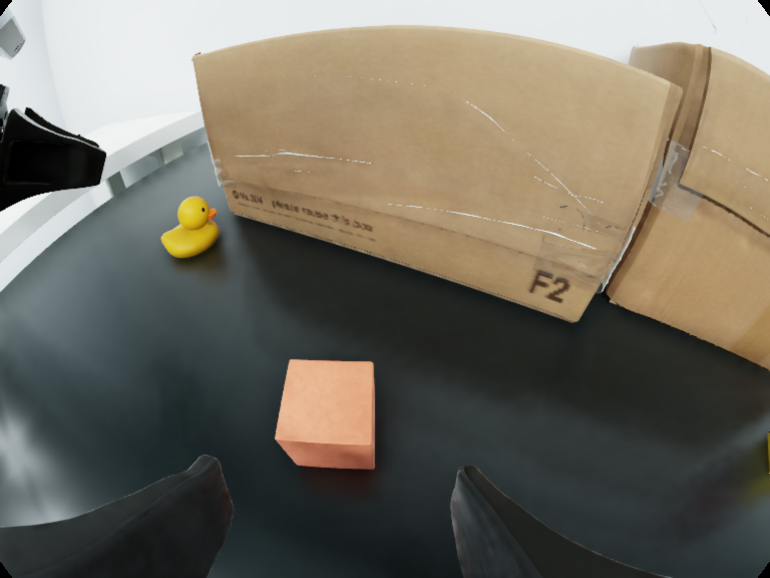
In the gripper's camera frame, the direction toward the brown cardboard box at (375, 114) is up.
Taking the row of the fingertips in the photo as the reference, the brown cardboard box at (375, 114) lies above it.
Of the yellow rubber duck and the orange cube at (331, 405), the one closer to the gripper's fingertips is the orange cube.
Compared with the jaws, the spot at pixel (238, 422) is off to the left.
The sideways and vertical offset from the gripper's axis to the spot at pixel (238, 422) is 6 cm to the left and 2 cm down.
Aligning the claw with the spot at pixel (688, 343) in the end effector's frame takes 24 cm to the right and 0 cm up.
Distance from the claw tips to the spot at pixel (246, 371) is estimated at 11 cm.
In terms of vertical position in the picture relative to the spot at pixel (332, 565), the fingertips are further up.
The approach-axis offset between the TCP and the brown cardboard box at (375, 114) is 10 cm.
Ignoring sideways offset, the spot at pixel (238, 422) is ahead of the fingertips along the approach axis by 7 cm.
